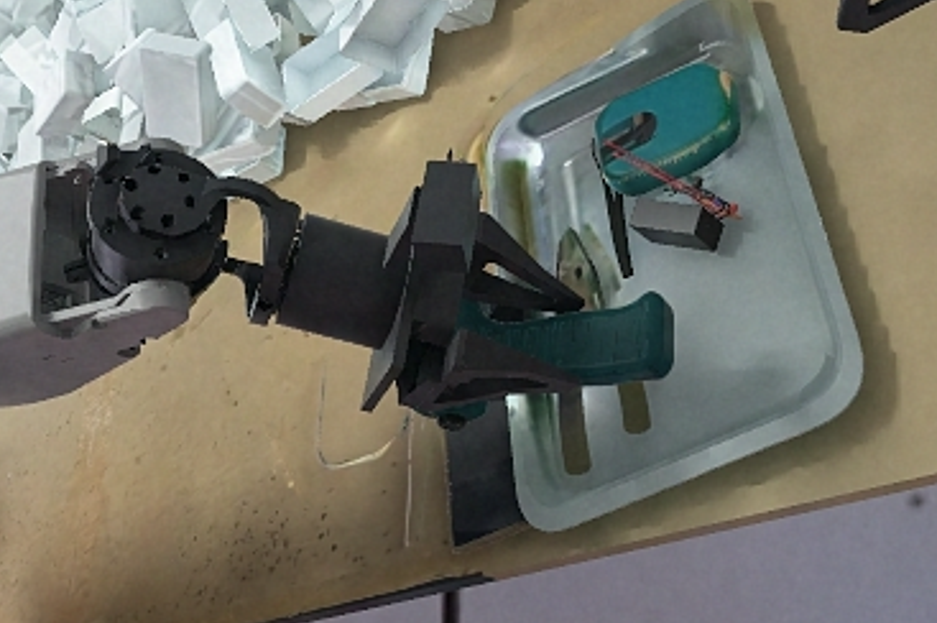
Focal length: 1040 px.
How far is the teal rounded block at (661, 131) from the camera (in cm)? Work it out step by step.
Actual size ~ 9.4 cm
Opposite edges: (600, 159), (737, 97)
Apparent size = sqrt((737 - 600)**2 + (159 - 97)**2) = 150 px
Depth = focal length * actual size / apparent size = 1040 * 9.4 / 150 = 65.2 cm
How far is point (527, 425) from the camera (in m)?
0.62
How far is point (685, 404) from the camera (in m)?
0.58
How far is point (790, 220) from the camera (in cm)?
59.4
